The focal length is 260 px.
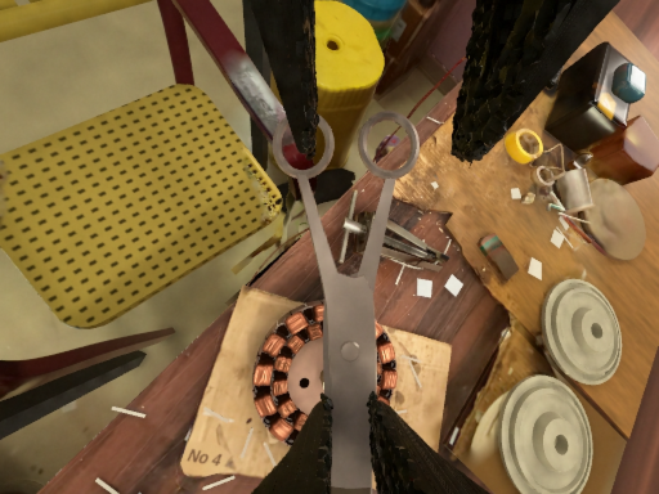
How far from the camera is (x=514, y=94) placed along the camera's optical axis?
5.6cm

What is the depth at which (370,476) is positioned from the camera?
0.083 metres

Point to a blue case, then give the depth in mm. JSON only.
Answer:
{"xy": [626, 90], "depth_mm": 359}

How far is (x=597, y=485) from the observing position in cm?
31.0

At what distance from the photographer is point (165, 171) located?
0.536 meters

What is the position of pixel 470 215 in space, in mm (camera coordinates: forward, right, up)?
(344, 189, 42)

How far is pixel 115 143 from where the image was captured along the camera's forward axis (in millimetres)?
521

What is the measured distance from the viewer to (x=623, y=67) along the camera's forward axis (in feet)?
1.204

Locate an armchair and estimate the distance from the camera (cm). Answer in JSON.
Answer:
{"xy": [152, 212], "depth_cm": 51.5}

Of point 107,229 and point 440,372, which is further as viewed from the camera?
point 107,229

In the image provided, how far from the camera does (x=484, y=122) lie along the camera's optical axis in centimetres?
6.6

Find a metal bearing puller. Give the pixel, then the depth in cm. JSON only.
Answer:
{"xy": [407, 236], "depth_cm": 29.8}

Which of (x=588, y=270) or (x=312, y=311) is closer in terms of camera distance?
(x=312, y=311)

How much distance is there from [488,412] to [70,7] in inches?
32.74

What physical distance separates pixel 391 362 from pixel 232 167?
1.691ft

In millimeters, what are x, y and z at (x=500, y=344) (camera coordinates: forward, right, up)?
(318, 212, -121)

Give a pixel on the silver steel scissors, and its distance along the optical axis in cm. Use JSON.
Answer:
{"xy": [352, 394], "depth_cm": 8.8}

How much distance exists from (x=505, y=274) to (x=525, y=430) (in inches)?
6.95

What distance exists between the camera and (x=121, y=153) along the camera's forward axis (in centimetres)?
52.1

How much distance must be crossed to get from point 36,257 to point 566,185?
877 millimetres

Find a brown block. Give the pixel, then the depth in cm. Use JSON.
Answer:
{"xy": [501, 259], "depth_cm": 33.2}

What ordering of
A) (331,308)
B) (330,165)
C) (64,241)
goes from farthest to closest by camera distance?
(330,165), (64,241), (331,308)
